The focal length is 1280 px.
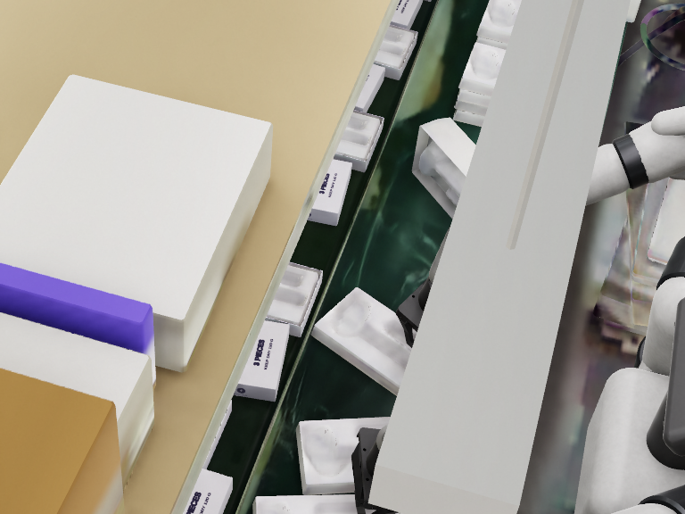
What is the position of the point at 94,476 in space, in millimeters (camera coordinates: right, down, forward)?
(-173, 153, 898)

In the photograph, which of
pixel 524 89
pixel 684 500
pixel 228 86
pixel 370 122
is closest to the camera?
pixel 524 89

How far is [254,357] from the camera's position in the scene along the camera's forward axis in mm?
1692

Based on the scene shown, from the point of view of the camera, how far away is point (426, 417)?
2.063 ft

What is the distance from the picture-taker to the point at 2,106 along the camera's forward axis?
133.0 centimetres

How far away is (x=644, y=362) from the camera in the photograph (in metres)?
1.415

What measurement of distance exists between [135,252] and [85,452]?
281 mm

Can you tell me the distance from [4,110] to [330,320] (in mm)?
603

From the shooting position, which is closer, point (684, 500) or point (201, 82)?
point (684, 500)

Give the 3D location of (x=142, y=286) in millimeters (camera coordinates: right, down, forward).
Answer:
(-170, 25, 1091)

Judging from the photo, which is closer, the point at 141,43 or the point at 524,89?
the point at 524,89

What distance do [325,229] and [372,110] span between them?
0.277 metres

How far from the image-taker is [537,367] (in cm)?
65.5

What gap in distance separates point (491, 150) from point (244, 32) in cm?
73.8

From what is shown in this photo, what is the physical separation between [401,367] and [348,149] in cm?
40.4

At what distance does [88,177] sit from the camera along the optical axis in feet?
3.840

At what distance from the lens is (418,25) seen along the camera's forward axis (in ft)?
7.299

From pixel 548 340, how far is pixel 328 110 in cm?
74.0

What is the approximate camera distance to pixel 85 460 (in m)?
0.868

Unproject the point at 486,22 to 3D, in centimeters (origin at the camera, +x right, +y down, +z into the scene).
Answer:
(23.9, -38.8, 212.5)

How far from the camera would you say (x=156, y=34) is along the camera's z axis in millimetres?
1427

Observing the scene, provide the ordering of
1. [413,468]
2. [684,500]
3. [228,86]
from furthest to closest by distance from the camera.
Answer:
[228,86] → [684,500] → [413,468]

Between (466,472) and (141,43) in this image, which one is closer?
(466,472)
